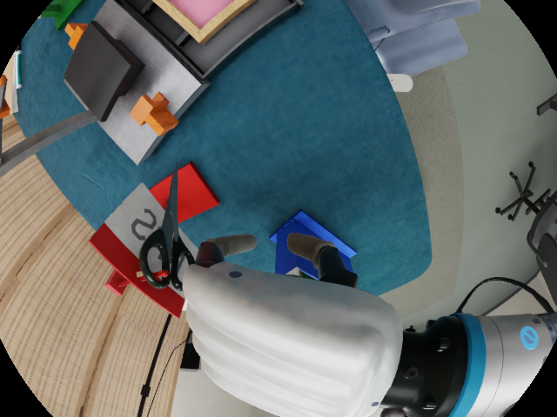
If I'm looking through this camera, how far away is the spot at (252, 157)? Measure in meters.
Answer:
0.303
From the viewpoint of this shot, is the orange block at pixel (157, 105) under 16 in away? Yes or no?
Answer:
yes
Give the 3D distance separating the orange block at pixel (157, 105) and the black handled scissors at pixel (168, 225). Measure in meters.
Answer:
0.137
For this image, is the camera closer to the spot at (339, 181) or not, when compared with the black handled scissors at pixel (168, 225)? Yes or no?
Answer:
no
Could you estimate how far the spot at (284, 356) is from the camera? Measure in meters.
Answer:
0.062
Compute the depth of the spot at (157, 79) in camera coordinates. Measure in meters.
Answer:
0.199
